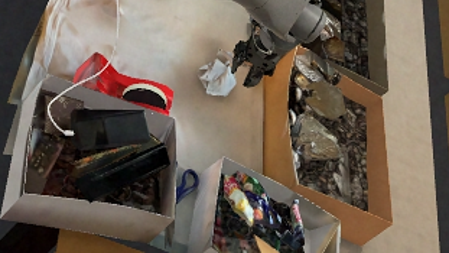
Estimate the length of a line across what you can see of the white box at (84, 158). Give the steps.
Real size ≈ 31.6 cm
Endpoints: (14, 144), (175, 176)
Apparent size = √((175 − 14)² + (176 − 144)²) = 164 px
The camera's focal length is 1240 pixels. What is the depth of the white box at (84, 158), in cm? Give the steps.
Depth = focal length × real size ÷ apparent size = 1240 × 31.6 ÷ 164 = 238.9 cm
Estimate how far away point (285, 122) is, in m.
2.587
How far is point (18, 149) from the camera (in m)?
2.247
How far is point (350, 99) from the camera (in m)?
2.804
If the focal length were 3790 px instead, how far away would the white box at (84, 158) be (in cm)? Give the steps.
Depth = focal length × real size ÷ apparent size = 3790 × 31.6 ÷ 164 = 730.3 cm
